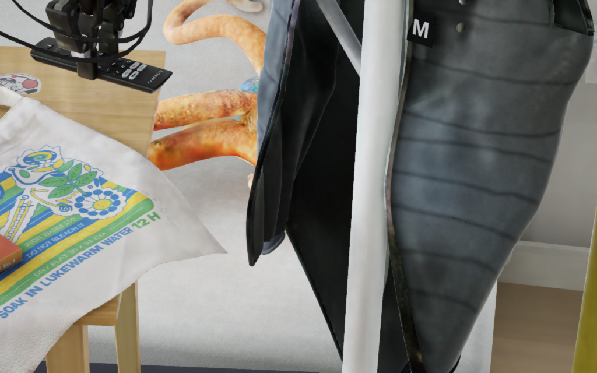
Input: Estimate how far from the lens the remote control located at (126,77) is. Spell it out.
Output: Five feet.
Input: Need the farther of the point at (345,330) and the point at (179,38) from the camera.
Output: The point at (179,38).
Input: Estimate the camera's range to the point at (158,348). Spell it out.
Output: Seven feet.
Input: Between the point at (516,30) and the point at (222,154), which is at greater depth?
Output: The point at (222,154).
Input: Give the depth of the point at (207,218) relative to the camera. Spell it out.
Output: Eight feet.
